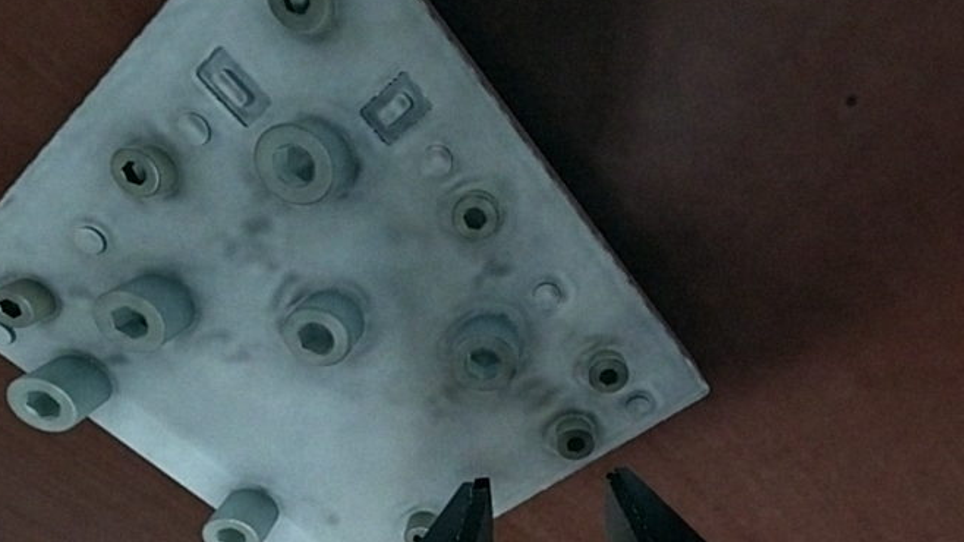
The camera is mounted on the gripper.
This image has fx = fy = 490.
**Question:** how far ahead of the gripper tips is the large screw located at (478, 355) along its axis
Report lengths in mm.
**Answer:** 12mm

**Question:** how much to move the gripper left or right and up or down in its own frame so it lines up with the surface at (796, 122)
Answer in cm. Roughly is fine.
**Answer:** right: 6cm / up: 7cm

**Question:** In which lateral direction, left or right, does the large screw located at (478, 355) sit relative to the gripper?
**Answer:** left

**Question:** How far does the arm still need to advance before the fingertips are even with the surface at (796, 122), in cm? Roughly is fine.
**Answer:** 5cm

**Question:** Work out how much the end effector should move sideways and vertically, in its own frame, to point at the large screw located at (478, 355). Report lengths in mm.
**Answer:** left: 13mm / up: 25mm

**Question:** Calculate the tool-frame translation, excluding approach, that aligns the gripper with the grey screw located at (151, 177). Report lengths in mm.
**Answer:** left: 64mm / up: 59mm

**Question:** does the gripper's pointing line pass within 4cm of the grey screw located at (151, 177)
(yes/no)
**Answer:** no

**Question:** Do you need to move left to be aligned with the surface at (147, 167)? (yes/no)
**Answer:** yes

